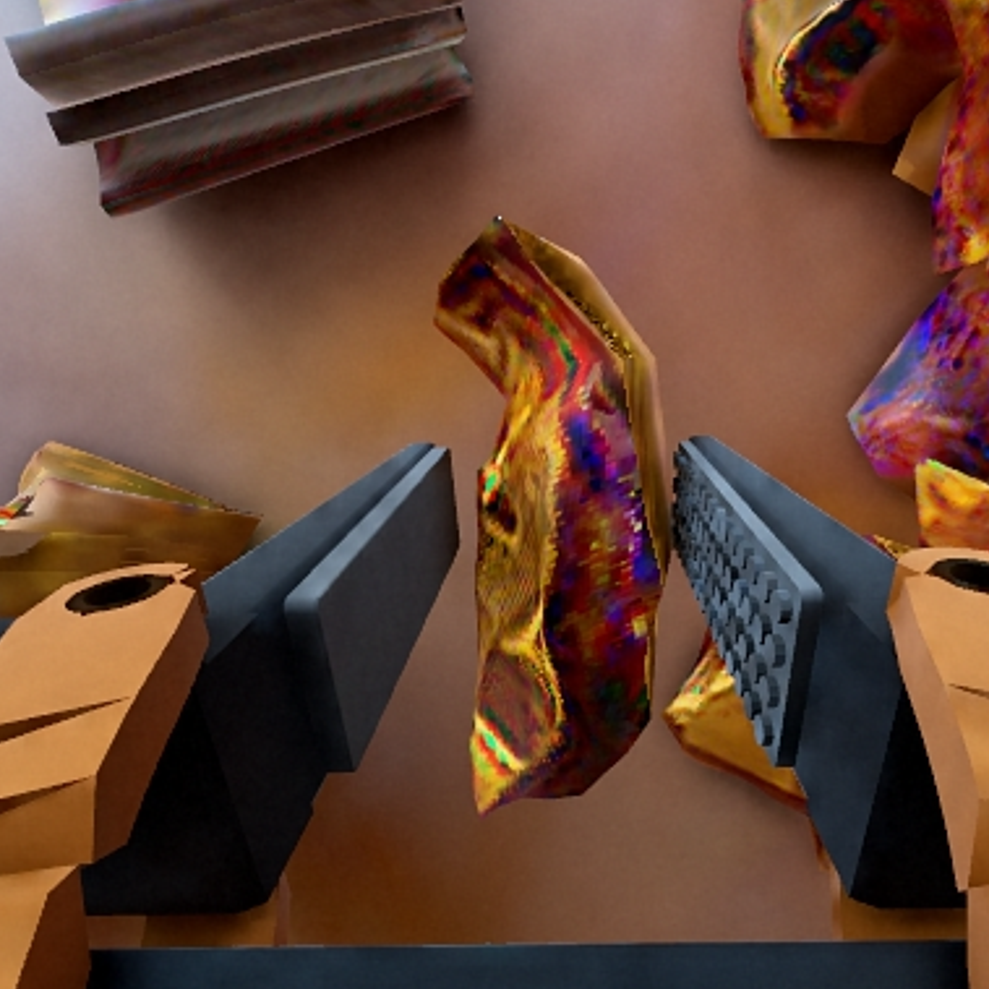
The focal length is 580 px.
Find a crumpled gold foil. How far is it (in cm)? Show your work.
Pixel: (536, 504)
Opposite edges: (538, 237), (585, 790)
Apparent span = sqrt((585 - 538)**2 + (790 - 237)**2) = 555 px
True span ~ 9.5 cm
Distance = focal length * true span / apparent span = 580 * 9.5 / 555 = 9.9 cm
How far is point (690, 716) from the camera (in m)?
0.180
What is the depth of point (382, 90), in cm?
16.5
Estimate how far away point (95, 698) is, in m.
0.030
